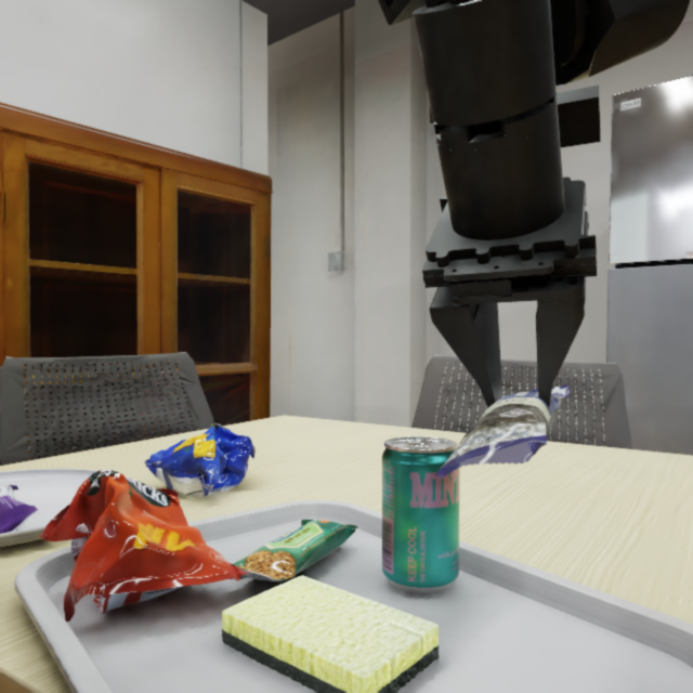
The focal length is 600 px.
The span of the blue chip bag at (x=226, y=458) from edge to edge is 7.3 centimeters.
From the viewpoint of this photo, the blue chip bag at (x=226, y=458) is 72.9 centimeters away.
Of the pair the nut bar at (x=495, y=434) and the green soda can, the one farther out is the green soda can.
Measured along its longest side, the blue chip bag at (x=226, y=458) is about 11.2 centimeters.
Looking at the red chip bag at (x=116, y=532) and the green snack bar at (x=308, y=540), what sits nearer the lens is the red chip bag.
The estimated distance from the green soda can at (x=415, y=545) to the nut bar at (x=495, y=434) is 20.2 centimeters.
